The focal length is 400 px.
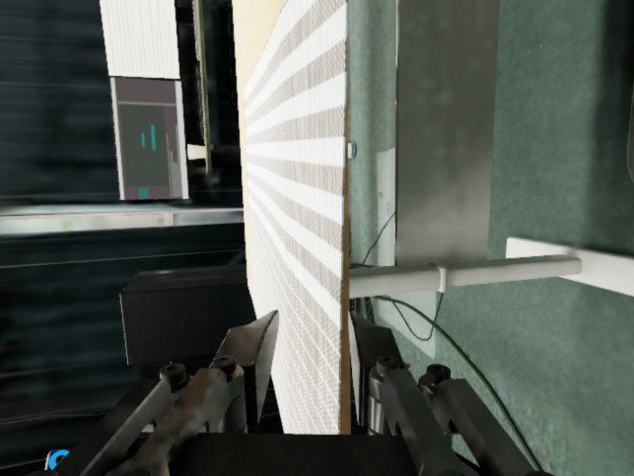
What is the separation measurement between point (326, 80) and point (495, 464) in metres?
0.148

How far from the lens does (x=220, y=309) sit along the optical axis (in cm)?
187.2

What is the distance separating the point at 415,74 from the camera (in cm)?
65.2

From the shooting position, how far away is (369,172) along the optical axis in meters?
1.822

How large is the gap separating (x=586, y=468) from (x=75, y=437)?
1.663 m

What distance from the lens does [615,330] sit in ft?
2.299

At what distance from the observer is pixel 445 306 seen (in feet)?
4.099

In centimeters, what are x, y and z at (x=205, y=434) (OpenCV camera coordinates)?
(-2.3, 4.1, 8.4)

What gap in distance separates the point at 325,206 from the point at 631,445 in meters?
0.827

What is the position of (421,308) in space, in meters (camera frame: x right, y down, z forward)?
(0.367, 0.249, 1.400)

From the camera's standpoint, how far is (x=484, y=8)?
667 millimetres

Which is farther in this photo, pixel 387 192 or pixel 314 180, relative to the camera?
pixel 387 192

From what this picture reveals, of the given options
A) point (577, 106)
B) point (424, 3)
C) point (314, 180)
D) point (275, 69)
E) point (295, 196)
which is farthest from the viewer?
point (577, 106)

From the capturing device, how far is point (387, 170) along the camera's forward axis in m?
1.630

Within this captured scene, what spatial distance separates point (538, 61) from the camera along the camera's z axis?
85.3 centimetres

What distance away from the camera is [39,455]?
149.9cm

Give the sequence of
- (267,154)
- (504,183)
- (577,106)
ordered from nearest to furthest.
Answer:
(267,154)
(577,106)
(504,183)

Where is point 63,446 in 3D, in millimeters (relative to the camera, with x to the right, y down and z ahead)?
(-955, 790, 1519)

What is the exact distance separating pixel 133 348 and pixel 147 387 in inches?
76.06

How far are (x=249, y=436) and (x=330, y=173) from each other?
0.370ft

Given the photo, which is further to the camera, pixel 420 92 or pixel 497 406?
pixel 497 406

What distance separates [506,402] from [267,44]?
1.017m

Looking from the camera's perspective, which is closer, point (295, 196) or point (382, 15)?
point (295, 196)
